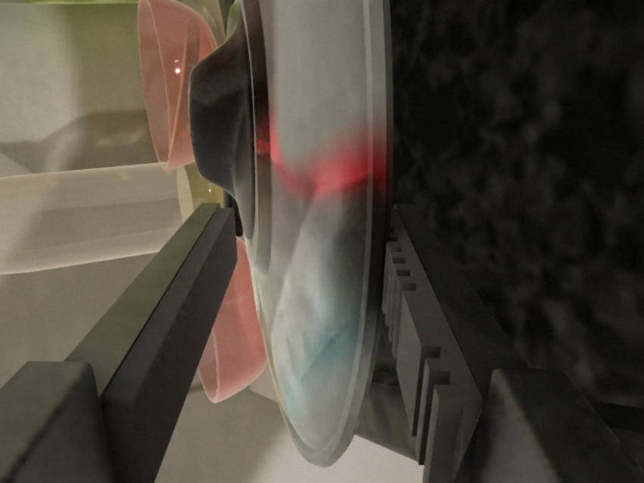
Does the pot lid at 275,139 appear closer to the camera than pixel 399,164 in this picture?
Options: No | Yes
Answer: Yes
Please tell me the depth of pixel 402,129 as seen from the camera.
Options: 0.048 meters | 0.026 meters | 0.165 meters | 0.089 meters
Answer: 0.165 meters
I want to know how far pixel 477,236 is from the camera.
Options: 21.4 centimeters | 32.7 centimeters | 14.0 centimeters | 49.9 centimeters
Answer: 14.0 centimeters
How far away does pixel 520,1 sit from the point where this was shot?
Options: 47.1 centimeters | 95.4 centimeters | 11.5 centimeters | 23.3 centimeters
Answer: 11.5 centimeters
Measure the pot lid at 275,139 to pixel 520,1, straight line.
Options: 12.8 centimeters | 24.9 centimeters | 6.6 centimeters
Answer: 6.6 centimeters
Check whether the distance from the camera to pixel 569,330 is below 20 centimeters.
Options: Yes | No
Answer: Yes
